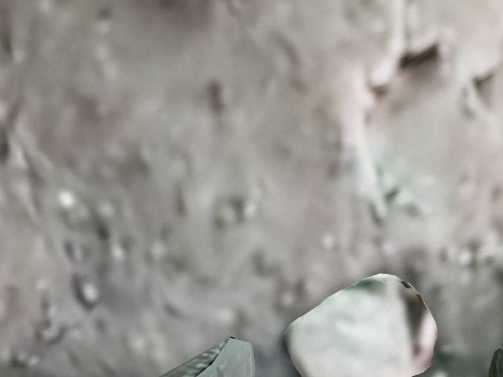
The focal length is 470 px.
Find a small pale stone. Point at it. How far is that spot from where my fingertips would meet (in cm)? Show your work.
Where the fingertips would meet: at (370, 334), depth ≈ 9.0 cm
Small pale stone: at (348, 345), depth ≈ 9.9 cm
Forward = object depth − fingertip depth = 9.9 − 9.0 = 0.9 cm
Right of the fingertips ≈ -0.4 cm
Down from the fingertips ≈ 0.5 cm
Distance = √(forward² + right² + down²) = √(0.9² + (-0.4)² + 0.5²) = 1.1 cm
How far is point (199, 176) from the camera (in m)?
0.103
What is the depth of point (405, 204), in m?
0.105
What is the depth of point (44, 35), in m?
0.101
